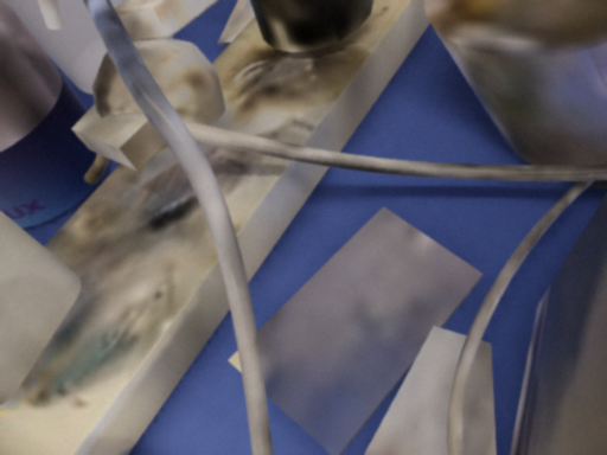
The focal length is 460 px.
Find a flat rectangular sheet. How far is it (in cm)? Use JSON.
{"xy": [370, 279], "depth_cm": 14.3}
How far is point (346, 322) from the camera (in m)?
0.137
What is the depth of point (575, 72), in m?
0.126
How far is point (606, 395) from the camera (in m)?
0.063
